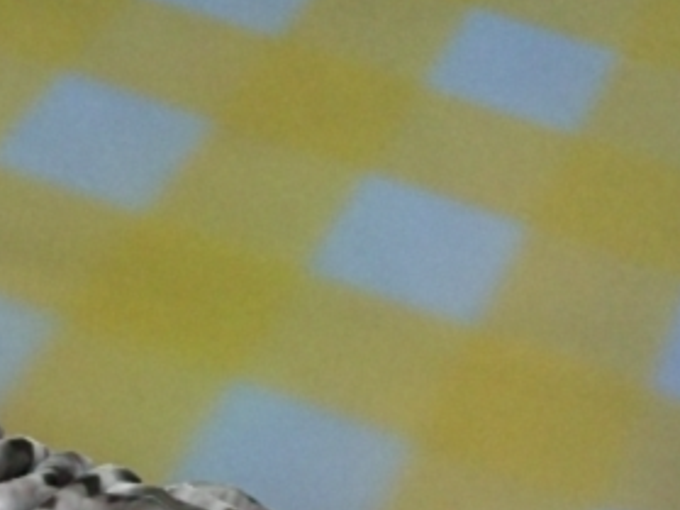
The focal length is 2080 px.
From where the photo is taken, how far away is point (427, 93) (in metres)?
0.353

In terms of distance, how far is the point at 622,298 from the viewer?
12.53 inches

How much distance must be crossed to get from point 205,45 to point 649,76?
7.7 cm

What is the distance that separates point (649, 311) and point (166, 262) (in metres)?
0.073

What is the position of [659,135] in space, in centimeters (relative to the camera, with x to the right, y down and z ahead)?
(5.3, -2.0, 35.3)

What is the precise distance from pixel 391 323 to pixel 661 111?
78 millimetres

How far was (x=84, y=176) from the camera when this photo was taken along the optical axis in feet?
1.064

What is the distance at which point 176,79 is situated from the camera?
34.7 centimetres

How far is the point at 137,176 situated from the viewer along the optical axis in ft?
1.069

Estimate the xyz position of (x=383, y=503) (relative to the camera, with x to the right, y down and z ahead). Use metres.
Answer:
(0.006, 0.033, 0.278)

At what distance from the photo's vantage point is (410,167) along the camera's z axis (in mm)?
337

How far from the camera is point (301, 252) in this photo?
12.47 inches

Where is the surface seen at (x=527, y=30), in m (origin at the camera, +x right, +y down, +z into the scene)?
(0.033, -0.040, 0.372)

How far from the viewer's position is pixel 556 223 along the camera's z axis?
1.085ft

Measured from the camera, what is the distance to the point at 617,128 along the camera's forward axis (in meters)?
0.353

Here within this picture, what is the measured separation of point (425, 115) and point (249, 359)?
7.0 cm
